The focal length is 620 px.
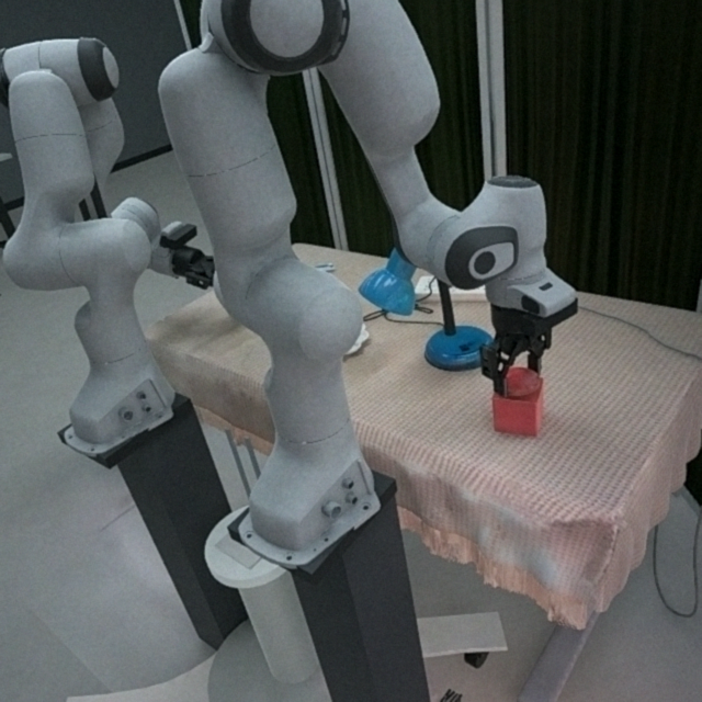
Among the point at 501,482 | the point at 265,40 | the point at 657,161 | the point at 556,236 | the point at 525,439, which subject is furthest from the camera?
the point at 556,236

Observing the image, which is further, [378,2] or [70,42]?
[70,42]

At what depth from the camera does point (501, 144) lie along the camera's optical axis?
1.517 meters

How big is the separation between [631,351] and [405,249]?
0.549 metres

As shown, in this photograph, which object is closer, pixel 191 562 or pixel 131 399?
pixel 131 399

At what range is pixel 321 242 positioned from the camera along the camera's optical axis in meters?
2.048

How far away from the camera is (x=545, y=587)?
95.5 centimetres

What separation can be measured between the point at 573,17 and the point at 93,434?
1285 millimetres

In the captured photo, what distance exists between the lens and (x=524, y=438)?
102.1 cm

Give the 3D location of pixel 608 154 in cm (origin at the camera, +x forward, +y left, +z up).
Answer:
(141.1, -58.6, 44.8)

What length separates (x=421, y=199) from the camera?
882 millimetres

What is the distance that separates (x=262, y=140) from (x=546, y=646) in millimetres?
1321

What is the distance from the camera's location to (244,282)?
0.766 meters

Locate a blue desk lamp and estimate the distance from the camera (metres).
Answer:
(455, 344), 1.246 metres

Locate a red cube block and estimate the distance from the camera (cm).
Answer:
[516,420], 101.5 cm

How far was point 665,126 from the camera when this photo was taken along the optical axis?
4.345 feet

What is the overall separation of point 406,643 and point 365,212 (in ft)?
4.000

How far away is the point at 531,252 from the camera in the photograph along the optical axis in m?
0.856

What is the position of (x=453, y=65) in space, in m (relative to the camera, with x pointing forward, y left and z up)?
(1.500, -0.248, 0.692)
